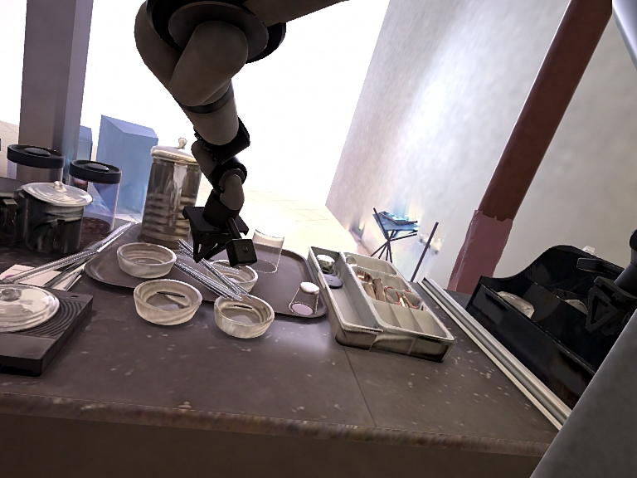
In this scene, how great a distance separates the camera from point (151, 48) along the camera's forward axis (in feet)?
0.883

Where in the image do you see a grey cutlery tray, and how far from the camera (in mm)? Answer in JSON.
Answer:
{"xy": [383, 325], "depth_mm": 665}

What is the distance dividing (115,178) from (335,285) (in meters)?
0.548

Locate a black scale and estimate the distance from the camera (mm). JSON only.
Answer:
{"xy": [31, 351], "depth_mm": 407}

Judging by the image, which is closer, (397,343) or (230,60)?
(230,60)

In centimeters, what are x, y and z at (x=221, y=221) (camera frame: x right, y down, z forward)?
(-16.1, -3.0, 59.5)

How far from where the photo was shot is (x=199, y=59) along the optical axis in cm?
22.9

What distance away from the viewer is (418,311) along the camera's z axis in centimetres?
77.7

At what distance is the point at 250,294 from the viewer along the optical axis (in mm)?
734

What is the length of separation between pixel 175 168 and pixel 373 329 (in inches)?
20.24

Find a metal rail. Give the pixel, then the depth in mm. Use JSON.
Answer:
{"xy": [488, 343], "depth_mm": 822}

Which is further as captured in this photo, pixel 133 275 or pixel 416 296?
pixel 416 296

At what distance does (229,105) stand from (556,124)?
1.900 metres

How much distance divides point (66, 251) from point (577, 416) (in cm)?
77.9

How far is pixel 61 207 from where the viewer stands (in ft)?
2.075

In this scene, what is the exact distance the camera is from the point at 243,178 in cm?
55.3

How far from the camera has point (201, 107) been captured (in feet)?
1.139

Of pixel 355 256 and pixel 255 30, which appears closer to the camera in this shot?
pixel 255 30

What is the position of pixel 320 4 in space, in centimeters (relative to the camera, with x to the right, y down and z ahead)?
(0.1, -14.0, 21.4)

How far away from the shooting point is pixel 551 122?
1.728 m

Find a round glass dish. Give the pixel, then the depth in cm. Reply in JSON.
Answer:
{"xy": [231, 315], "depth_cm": 63.1}
